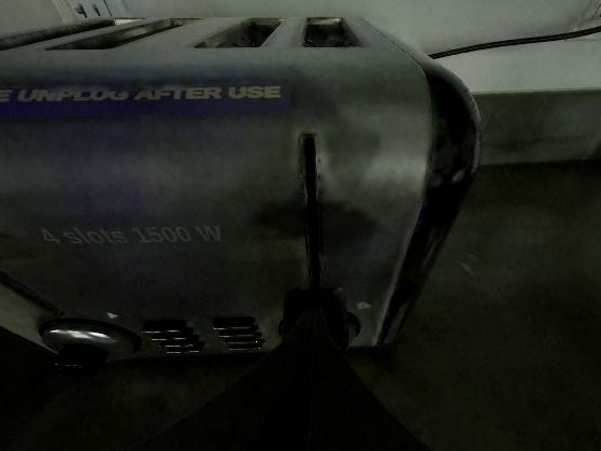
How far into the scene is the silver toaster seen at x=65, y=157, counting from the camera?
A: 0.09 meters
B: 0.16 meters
A
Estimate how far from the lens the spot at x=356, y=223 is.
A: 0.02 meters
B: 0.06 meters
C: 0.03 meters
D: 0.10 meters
D
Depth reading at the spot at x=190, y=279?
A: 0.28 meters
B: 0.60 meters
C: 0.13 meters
C
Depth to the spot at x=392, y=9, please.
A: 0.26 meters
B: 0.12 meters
A
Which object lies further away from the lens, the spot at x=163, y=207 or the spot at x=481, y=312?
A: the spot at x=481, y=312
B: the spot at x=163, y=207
A
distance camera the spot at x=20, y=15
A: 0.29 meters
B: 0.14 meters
A
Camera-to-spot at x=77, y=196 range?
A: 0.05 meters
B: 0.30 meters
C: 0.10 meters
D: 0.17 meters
C
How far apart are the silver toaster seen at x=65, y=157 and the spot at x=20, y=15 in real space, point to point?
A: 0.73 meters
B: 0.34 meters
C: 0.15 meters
B
